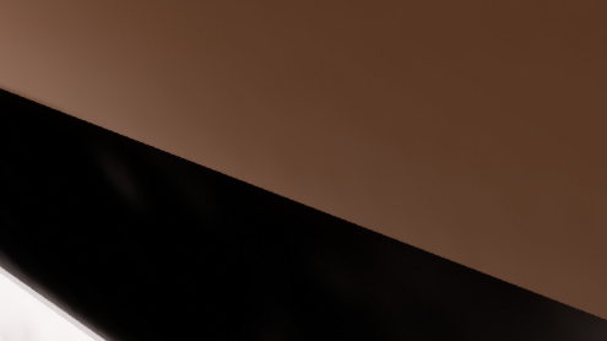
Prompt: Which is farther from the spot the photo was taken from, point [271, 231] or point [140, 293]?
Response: Point [140, 293]

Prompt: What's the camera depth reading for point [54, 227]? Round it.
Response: Around 1.4 m

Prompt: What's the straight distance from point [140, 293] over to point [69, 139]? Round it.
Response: Around 0.4 m

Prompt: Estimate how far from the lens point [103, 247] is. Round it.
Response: Around 1.2 m

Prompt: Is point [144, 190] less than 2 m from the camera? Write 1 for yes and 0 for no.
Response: 1

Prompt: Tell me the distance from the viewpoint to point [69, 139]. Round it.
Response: Around 1.0 m

